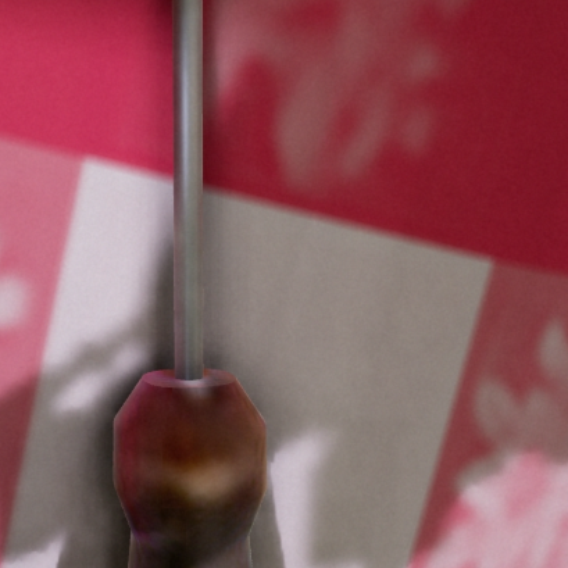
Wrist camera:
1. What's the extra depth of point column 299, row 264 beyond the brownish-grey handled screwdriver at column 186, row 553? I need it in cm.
The depth gap between the brownish-grey handled screwdriver at column 186, row 553 and the farther point column 299, row 264 is 2.4 cm.
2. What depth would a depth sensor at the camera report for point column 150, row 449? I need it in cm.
The distance between the camera and point column 150, row 449 comes out to 14.6 cm.
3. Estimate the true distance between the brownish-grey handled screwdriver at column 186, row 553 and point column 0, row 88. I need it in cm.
The Euclidean distance from the brownish-grey handled screwdriver at column 186, row 553 to point column 0, row 88 measures 8.9 cm.
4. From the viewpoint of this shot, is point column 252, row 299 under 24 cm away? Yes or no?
Yes.
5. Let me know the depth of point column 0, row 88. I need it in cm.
The z-distance from the camera to point column 0, row 88 is 15.3 cm.
